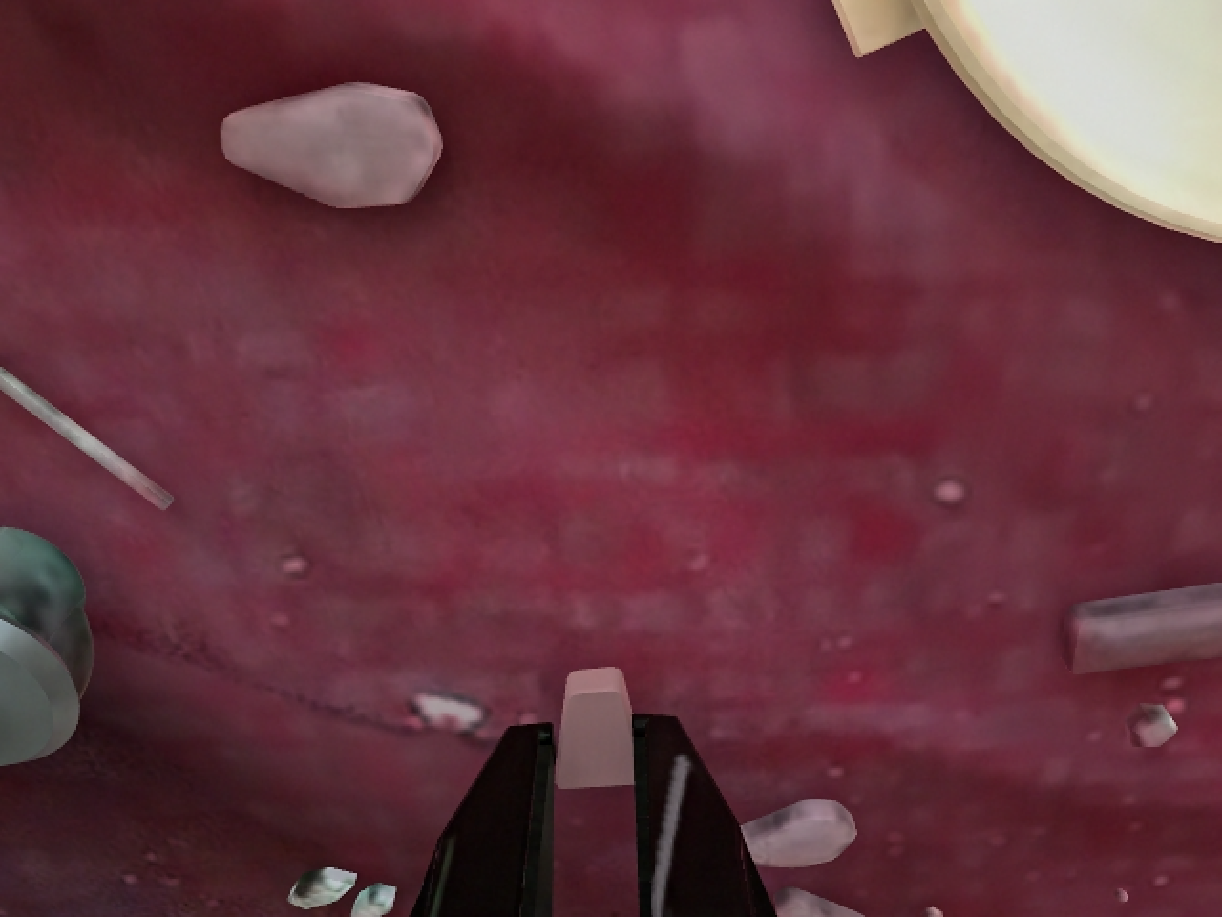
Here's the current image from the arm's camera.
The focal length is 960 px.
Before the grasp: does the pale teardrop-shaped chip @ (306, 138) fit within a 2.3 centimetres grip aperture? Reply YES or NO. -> YES
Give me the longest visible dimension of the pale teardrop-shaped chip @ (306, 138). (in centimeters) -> 1.9
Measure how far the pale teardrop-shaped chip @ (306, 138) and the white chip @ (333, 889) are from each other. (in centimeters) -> 10.1
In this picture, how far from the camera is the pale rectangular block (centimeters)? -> 10.8
